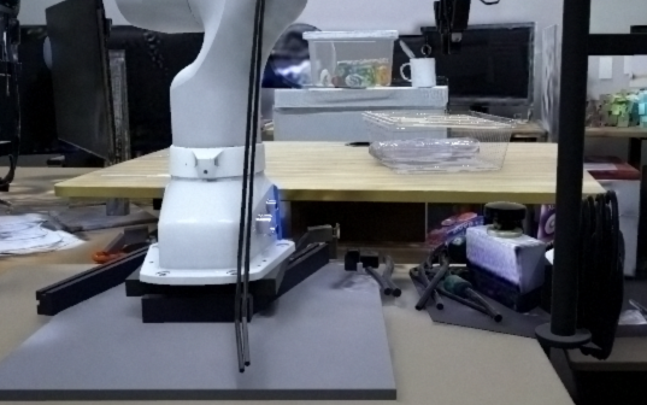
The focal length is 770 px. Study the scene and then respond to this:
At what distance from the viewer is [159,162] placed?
1569 millimetres

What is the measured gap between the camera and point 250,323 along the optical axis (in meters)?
0.862

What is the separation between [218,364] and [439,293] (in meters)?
0.333

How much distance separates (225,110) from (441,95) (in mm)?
1251

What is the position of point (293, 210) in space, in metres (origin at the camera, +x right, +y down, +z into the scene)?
(-0.091, 0.024, 2.338)

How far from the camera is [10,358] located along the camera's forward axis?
2.561ft

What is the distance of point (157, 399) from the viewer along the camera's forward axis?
27.73 inches

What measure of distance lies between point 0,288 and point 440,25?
865 millimetres

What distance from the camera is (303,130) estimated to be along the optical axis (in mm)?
2154

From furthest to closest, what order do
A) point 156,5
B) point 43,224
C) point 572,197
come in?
point 43,224 → point 156,5 → point 572,197

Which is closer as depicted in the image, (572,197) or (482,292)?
(572,197)

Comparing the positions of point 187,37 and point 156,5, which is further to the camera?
point 187,37

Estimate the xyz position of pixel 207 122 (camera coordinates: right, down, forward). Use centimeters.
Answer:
(-13.7, -9.5, 92.0)

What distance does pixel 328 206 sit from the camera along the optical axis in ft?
8.042

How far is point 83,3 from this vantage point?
62.92 inches

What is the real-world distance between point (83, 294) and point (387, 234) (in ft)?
5.123

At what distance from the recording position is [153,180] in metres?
1.338
